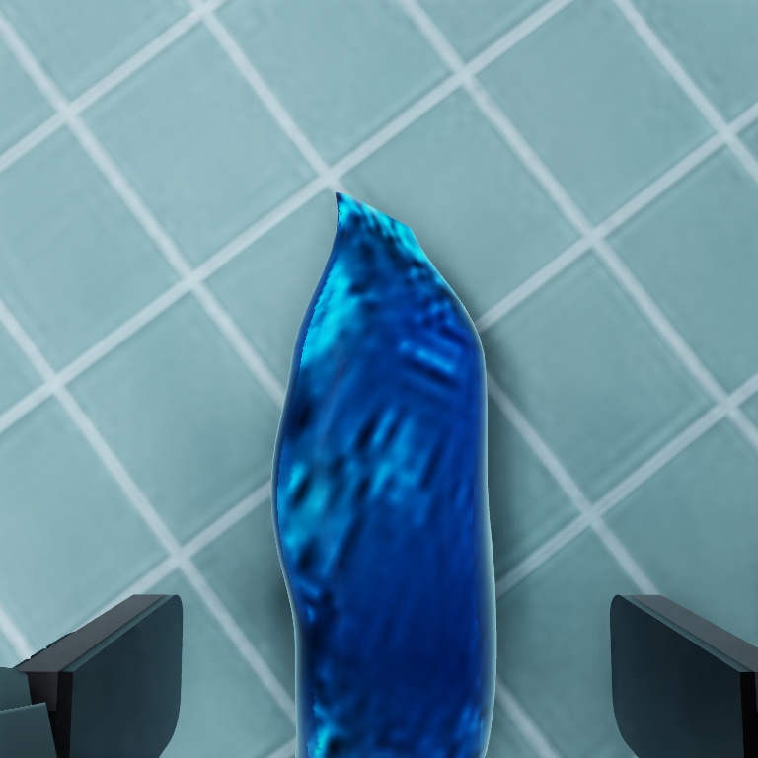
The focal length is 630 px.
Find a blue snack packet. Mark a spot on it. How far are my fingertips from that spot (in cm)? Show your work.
Where the fingertips would meet: pixel (396, 656), depth ≈ 10.4 cm
Blue snack packet: pixel (384, 388), depth ≈ 10.2 cm
Forward = object depth - fingertip depth = 10.2 - 10.4 = -0.2 cm
Right of the fingertips ≈ -0.2 cm
Down from the fingertips ≈ -4.4 cm
Distance = √(forward² + right² + down²) = √((-0.2)² + (-0.2)² + (-4.4)²) = 4.4 cm
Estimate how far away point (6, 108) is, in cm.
14.4
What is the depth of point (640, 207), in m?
0.142
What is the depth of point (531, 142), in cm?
14.3
